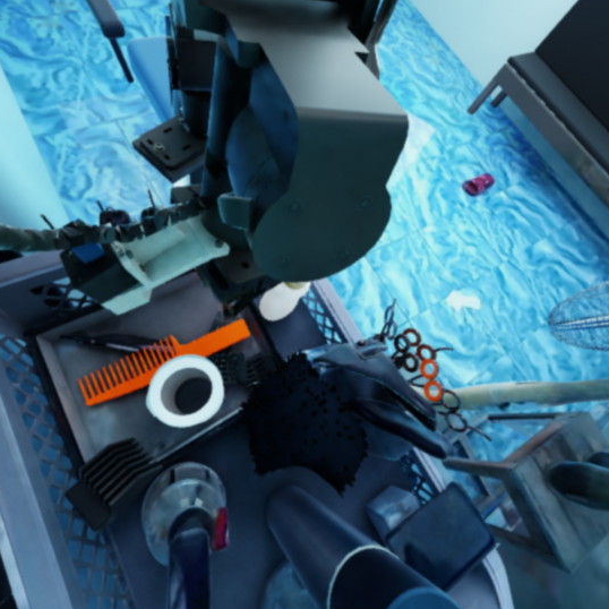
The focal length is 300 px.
<question>How much farther than the orange comb at [108, 394] is pixel [165, 133] from the camera, in mm?</question>
<answer>132</answer>
<question>The white paper roll at [169, 383] is how far from the camera, in mm?</question>
<answer>291</answer>
<question>What's the distance between the white paper roll at [169, 383] and pixel [517, 451], in mm?</question>
<answer>1112</answer>
<question>Give the depth of pixel [517, 451] relative to the camera. Report lengths in mm.</question>
<answer>966</answer>
<question>Find the depth of pixel [271, 157]. Report lengths in mm.</question>
<answer>105</answer>
<question>Estimate the true distance between the orange comb at [108, 394] and the black rectangular box at [440, 528]. Report lengths in mm.</question>
<answer>395</answer>
<question>Could you work out the distance between pixel [271, 157] and pixel [191, 487], in mm?</question>
<answer>255</answer>
